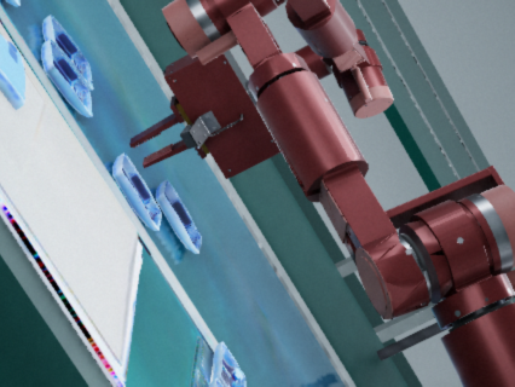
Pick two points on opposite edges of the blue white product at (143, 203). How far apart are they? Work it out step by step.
True size: about 10.8 cm
Endpoints: (116, 159), (159, 228)
Apparent size = sqrt((159 - 116)^2 + (228 - 159)^2) = 81 px
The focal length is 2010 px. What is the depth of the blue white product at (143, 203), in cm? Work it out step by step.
Depth = focal length * true size / apparent size = 2010 * 10.8 / 81 = 268.0 cm
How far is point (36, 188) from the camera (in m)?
2.24
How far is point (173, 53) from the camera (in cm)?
325.4
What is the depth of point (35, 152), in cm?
229.1
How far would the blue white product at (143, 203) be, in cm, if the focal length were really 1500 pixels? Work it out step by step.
Depth = focal length * true size / apparent size = 1500 * 10.8 / 81 = 200.0 cm
